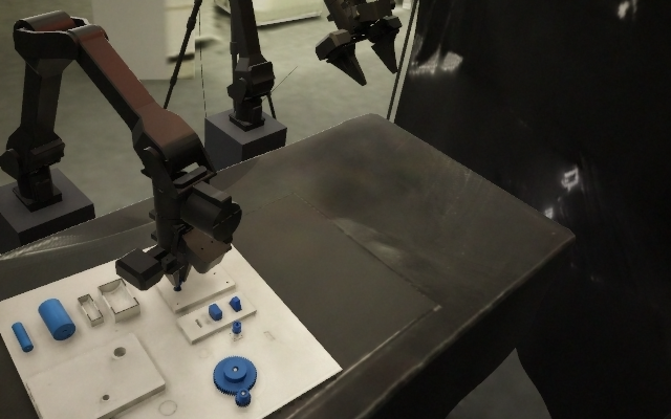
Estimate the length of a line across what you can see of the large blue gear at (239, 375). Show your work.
Actual size ≈ 6.2 cm
Endpoints: (213, 375), (256, 375)
Size in the image = 256 - 213 = 43 px
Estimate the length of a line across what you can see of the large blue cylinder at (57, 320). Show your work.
Actual size ≈ 6.6 cm
Endpoints: (45, 300), (68, 338)
Size in the image = √((68 - 45)² + (338 - 300)²) = 44 px
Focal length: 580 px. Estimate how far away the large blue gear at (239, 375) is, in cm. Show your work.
Distance from the camera = focal length × actual size / size in the image = 580 × 6.2 / 43 = 83.6 cm
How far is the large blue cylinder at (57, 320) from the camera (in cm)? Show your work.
Distance from the camera = focal length × actual size / size in the image = 580 × 6.6 / 44 = 87.0 cm
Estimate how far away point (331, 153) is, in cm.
134.8
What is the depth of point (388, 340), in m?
0.94
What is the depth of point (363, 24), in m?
1.03
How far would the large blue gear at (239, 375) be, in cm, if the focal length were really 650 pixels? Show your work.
Distance from the camera = focal length × actual size / size in the image = 650 × 6.2 / 43 = 93.7 cm
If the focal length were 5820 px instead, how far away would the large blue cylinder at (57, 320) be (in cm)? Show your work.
Distance from the camera = focal length × actual size / size in the image = 5820 × 6.6 / 44 = 873.0 cm
